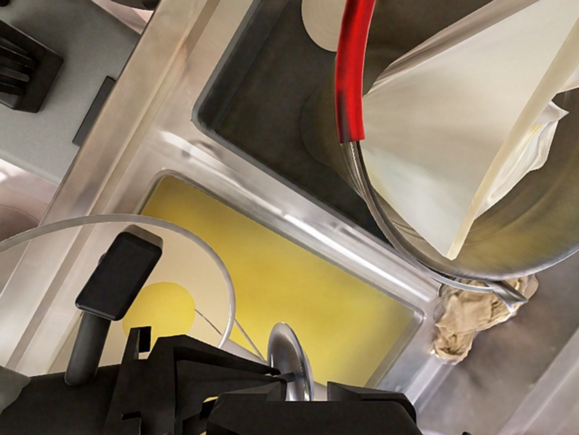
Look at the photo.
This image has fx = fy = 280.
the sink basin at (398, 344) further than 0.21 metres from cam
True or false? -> true
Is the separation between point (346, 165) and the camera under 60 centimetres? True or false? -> true
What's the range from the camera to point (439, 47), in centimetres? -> 26.2 centimetres
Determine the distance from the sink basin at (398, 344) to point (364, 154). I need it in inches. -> 11.6 inches
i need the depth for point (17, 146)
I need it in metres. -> 0.717 metres
